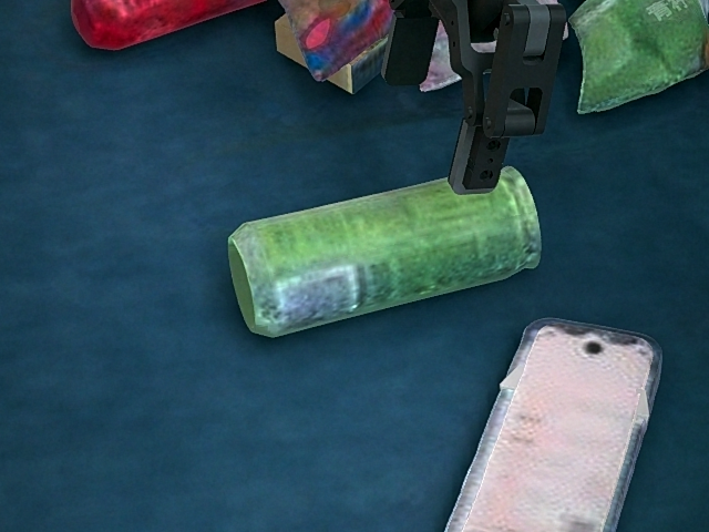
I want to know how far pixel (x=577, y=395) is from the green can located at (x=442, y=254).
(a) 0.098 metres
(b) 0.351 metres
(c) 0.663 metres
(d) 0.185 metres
a

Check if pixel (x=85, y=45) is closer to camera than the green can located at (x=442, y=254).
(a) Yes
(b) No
b

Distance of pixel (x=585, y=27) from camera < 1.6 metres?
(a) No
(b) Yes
b

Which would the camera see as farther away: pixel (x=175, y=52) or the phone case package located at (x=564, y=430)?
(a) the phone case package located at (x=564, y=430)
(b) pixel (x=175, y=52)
b

